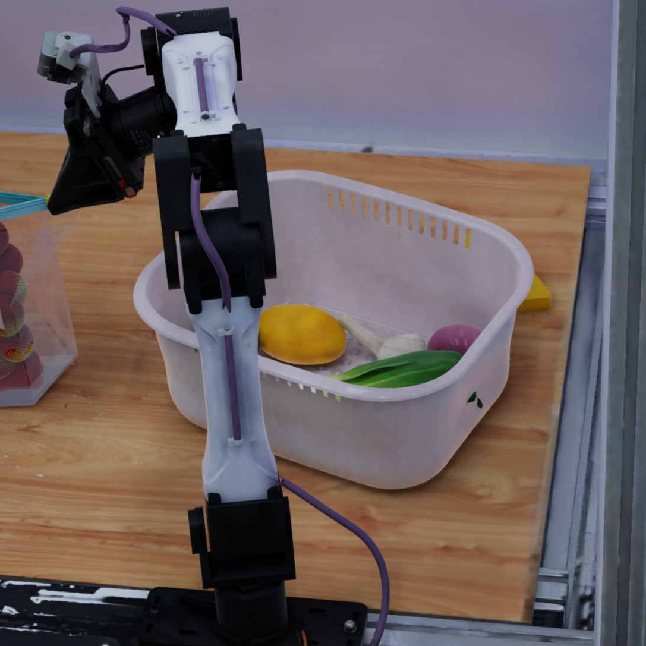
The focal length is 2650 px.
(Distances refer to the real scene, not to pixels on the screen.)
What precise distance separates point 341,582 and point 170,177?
0.468 meters

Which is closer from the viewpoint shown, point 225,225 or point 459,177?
point 225,225

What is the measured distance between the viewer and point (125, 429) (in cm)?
259.6

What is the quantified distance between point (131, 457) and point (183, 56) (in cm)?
46.3

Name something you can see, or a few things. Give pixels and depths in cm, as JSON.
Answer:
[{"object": "yellow mango", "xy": [309, 328], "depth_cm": 261.6}]

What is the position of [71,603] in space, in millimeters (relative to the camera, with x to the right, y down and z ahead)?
(-229, 255, 2407)

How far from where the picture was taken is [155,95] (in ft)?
7.867

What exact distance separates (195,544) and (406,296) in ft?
1.571

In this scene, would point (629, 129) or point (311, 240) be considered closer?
point (629, 129)

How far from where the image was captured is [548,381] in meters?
2.623

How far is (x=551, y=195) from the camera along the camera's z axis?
2.866m

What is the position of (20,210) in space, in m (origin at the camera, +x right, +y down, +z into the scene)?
(-0.283, -0.105, 2.478)

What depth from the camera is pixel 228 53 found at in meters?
2.288

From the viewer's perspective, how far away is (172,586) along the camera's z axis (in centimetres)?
242.2

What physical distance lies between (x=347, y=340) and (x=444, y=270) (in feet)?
0.434

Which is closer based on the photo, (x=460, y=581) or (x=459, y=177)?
(x=460, y=581)

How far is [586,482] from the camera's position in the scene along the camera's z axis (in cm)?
257.3

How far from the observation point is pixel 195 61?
2254 millimetres
